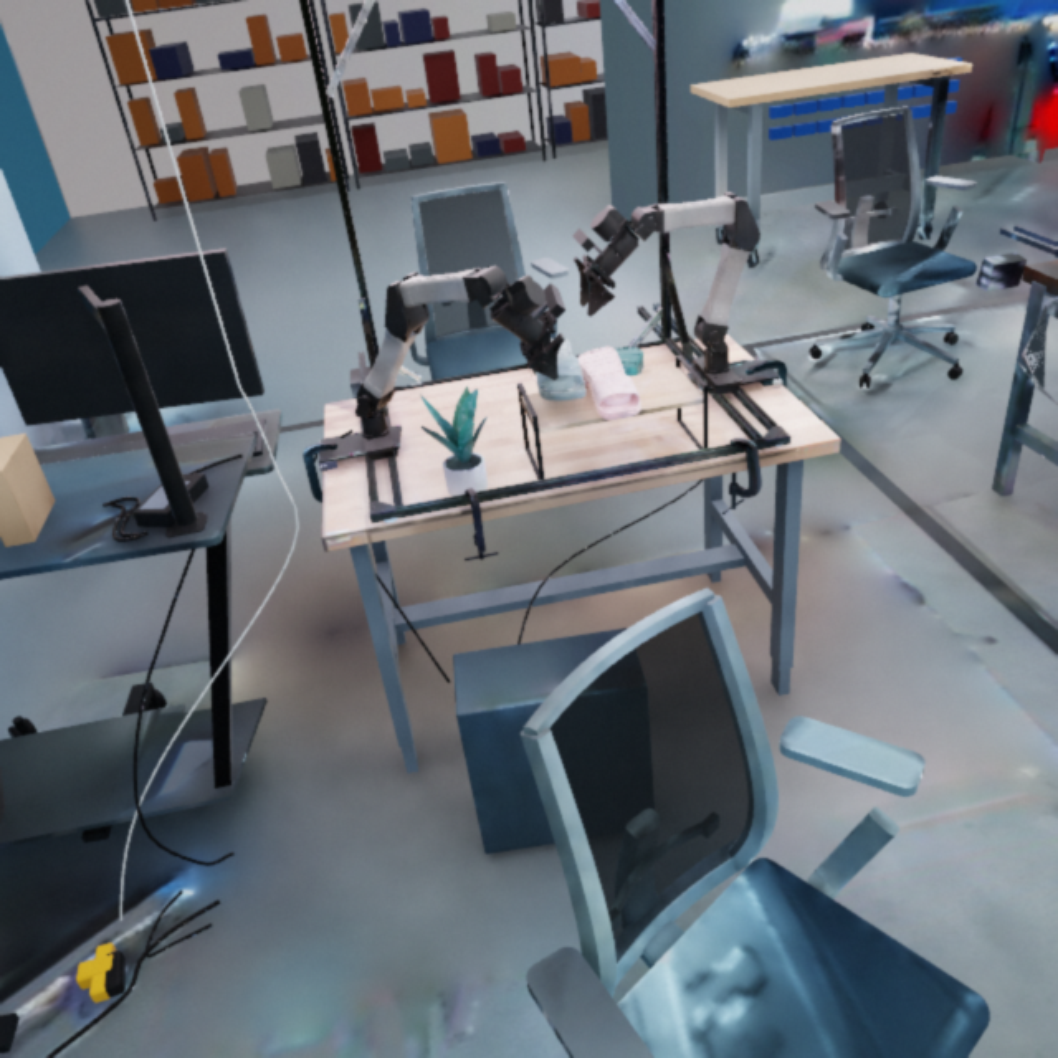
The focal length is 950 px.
Query: What's the camera's distance to the wooden shelf at x=675, y=382?
A: 2.27 m B: 1.57 m
Result: A
Query: What's the grasp width for the pink slipper at x=614, y=382?
A: 0.17 m B: 0.10 m C: 0.03 m D: 0.06 m
Result: B
Query: Estimate depth: the green plant.
A: 2.20 m B: 1.36 m
Result: A
